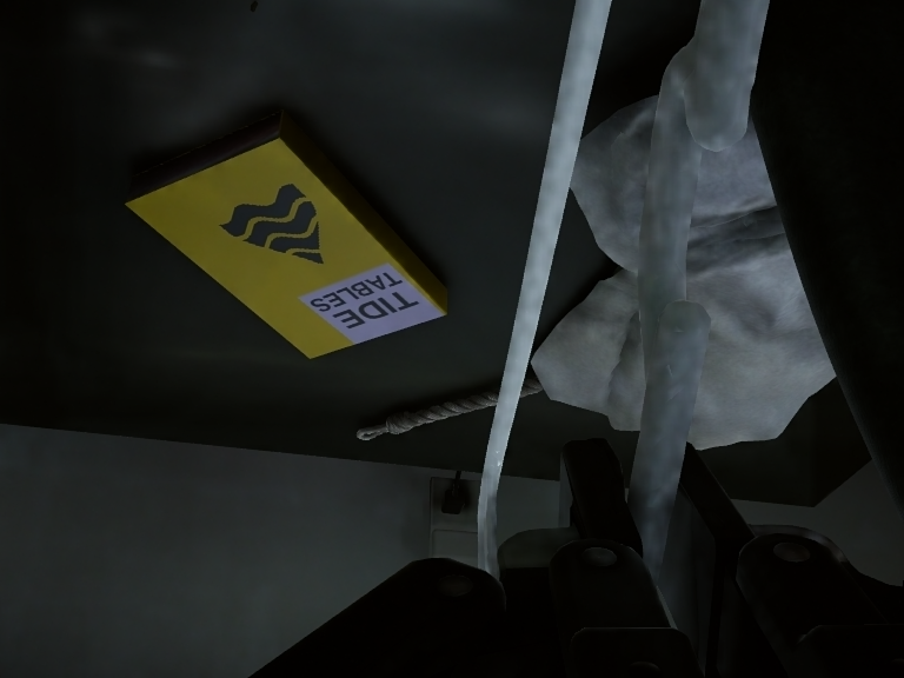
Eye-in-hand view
Along the approach axis only, how far from the fingertips to the yellow book seen at (276, 187)?
A) 228 mm
B) 385 mm
C) 135 mm

B)

does the gripper need to shift left to line up with the yellow book seen at (276, 187)
A) Yes
B) No

A)

